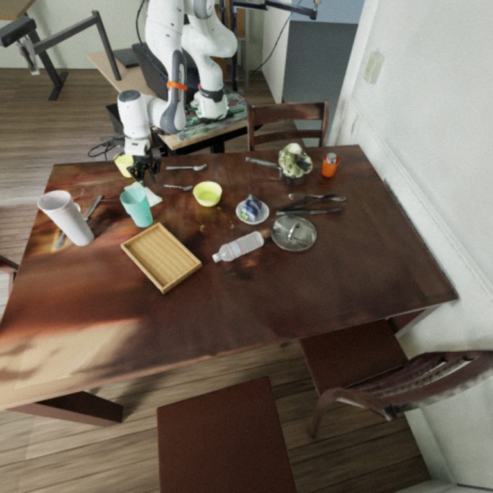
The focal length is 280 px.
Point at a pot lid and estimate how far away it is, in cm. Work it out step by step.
Location: (284, 228)
Edges: (270, 233), (316, 233)
Apparent span = 316 - 270 = 46 px
Real span ≈ 19.2 cm
Depth = focal length * real span / apparent span = 280 * 19.2 / 46 = 116.9 cm
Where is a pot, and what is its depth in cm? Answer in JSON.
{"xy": [303, 179], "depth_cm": 130.6}
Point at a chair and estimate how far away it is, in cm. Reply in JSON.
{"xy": [356, 373], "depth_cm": 112.6}
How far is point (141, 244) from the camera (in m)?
1.037
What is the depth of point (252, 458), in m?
0.934
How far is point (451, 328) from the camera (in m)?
1.106
